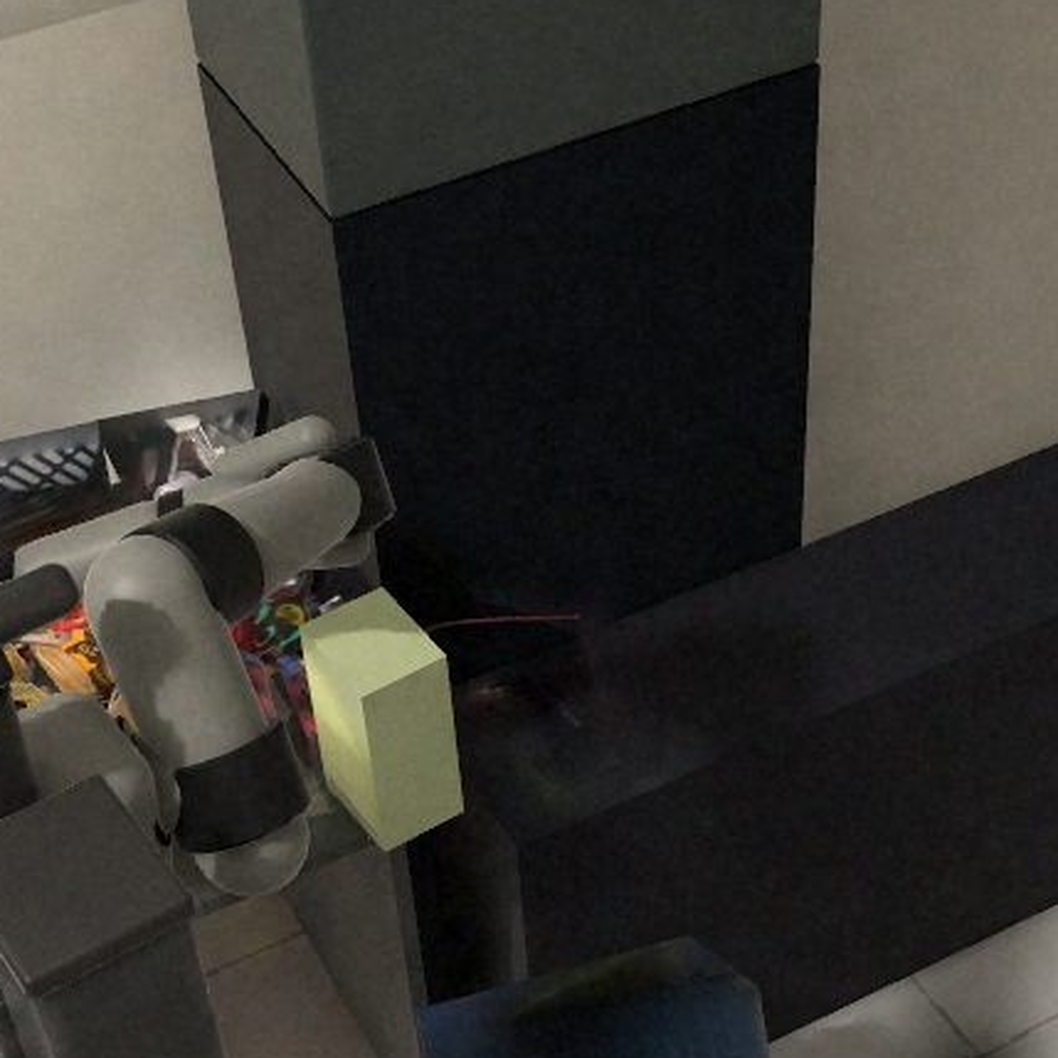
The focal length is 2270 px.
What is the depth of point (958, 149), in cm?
280.8
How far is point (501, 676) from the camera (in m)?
2.408
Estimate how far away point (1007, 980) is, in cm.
277.0
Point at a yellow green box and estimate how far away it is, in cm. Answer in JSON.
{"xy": [381, 681], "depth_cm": 191.2}
